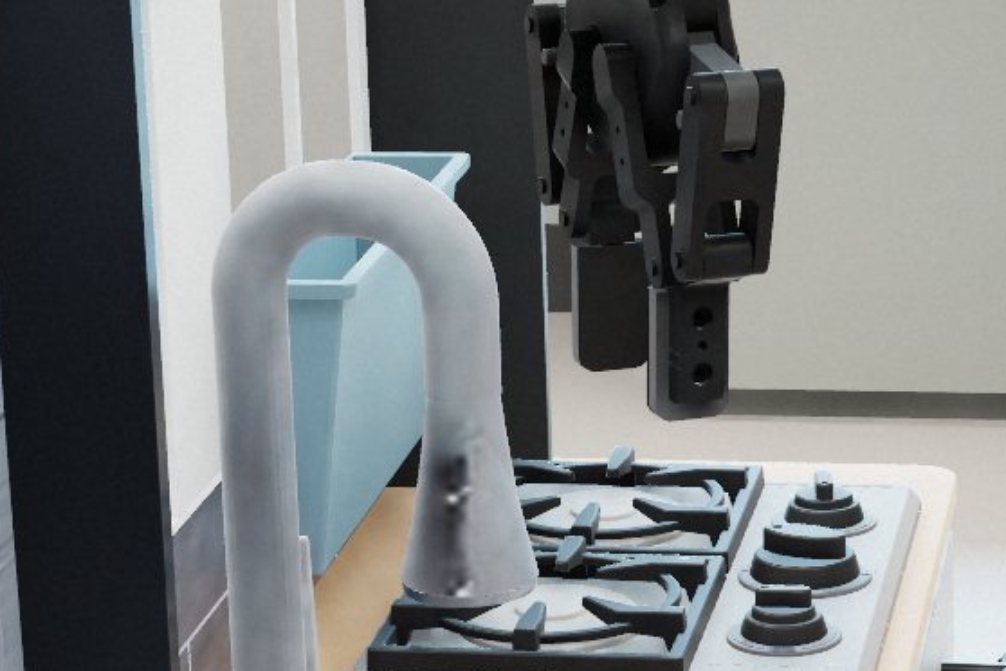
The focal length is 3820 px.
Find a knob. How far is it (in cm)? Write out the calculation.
Position in the image: (781, 554)
Edges: (755, 551), (857, 561)
Apparent size = sqrt((857 - 755)^2 + (561 - 551)^2) = 102 px
Actual size ≈ 4.5 cm
Distance = focal length * actual size / apparent size = 3820 * 4.5 / 102 = 168.5 cm
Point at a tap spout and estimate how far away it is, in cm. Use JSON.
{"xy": [466, 460], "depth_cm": 132.0}
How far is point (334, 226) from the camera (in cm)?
131.9
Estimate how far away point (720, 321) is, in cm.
105.6
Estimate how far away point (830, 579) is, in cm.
166.5
